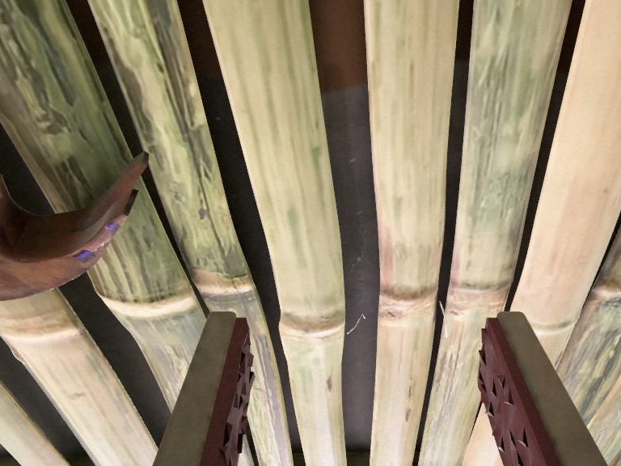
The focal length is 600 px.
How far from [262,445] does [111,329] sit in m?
0.114

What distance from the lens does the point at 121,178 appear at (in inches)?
7.40

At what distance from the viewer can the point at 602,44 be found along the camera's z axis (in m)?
0.162

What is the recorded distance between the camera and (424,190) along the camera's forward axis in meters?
0.209

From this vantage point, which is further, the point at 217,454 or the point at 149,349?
the point at 149,349

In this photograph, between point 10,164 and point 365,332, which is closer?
point 10,164

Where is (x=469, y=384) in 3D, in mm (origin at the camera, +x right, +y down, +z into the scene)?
(83, 79, 312)

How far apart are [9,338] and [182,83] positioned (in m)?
0.155

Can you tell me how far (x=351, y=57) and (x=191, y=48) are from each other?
52 mm

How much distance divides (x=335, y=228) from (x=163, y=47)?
88mm

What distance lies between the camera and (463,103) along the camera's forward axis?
0.689 feet

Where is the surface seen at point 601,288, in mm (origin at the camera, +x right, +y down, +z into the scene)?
(122, 23, 249)

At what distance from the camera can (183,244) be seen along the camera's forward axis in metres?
0.233

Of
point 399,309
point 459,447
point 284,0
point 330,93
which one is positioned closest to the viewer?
point 284,0

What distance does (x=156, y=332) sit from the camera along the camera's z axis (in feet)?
0.855

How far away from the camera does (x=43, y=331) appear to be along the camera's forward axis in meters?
0.255

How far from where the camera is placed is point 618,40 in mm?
160

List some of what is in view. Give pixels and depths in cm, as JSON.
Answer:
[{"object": "bamboo slat", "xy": [272, 57], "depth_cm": 16.8}]
